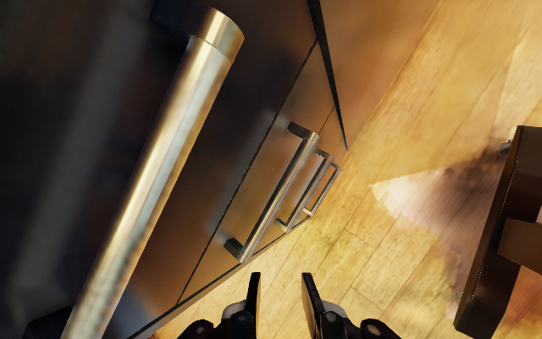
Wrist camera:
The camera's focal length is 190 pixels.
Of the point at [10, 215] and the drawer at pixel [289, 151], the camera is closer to the point at [10, 215].
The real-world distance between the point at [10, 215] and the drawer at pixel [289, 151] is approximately 224 millimeters.
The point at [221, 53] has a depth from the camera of 63 millimeters.
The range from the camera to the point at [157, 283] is 164 millimeters.
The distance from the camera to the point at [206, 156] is 133 millimeters.
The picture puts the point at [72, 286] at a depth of 101 millimeters.
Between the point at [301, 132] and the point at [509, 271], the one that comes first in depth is the point at [301, 132].
